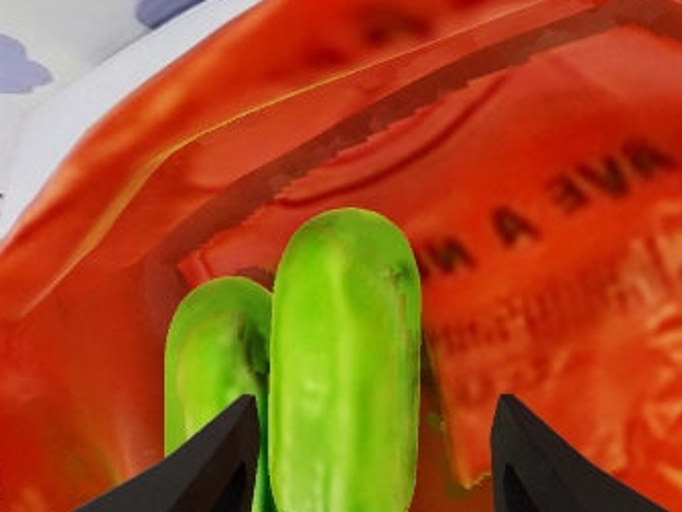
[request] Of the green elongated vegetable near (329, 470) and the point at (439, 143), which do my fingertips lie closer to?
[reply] The green elongated vegetable near (329, 470)
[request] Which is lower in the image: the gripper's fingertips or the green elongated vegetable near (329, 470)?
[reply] The green elongated vegetable near (329, 470)
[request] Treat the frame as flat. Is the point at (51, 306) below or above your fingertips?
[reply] Above
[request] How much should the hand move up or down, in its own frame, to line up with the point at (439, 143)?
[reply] Up 3.6 cm
